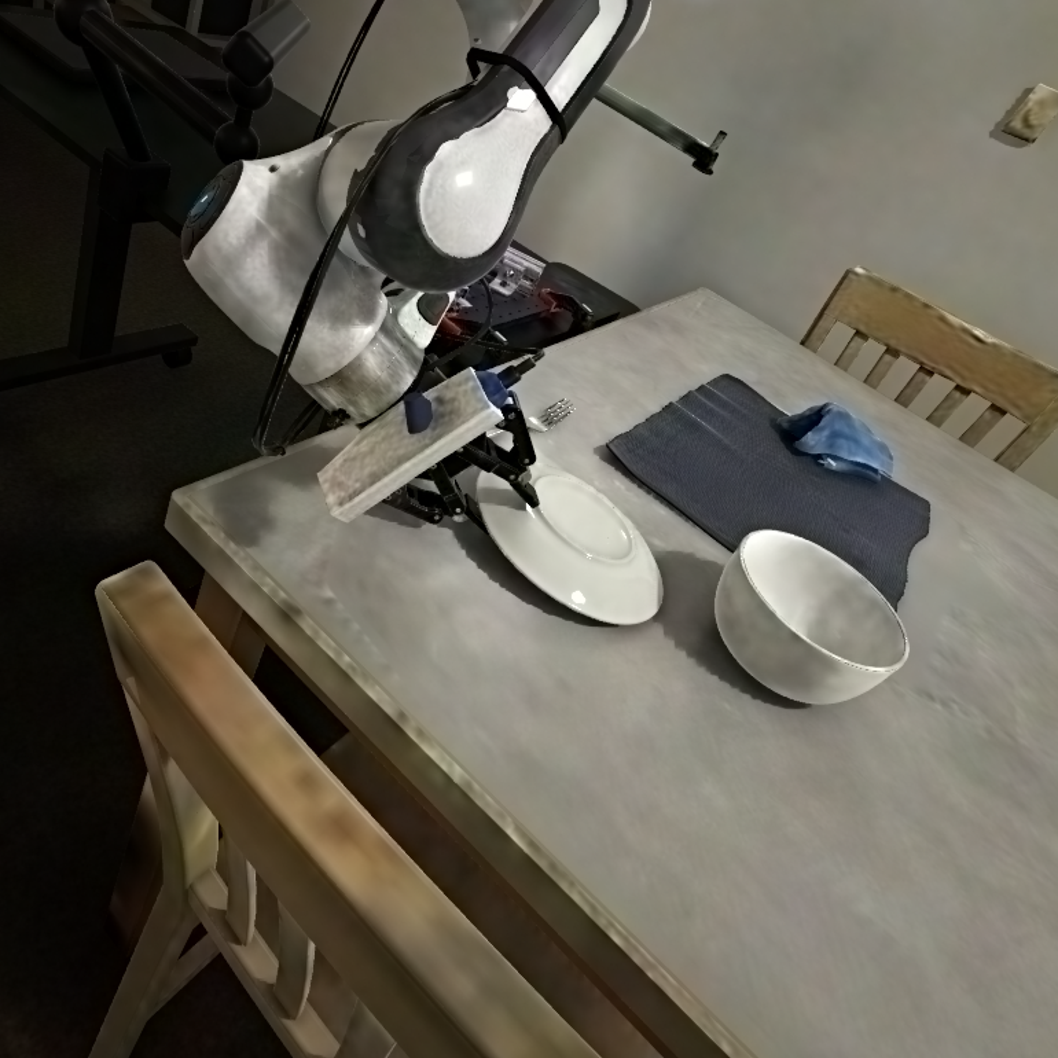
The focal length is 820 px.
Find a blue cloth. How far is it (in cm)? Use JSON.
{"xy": [834, 423], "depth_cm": 105.5}
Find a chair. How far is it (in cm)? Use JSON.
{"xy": [870, 302], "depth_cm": 148.4}
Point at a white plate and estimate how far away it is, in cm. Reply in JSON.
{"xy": [573, 568], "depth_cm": 66.8}
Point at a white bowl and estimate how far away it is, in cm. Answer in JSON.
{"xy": [815, 636], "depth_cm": 74.4}
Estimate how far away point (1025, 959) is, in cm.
55.9
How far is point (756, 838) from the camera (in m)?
0.56
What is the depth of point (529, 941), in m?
0.77
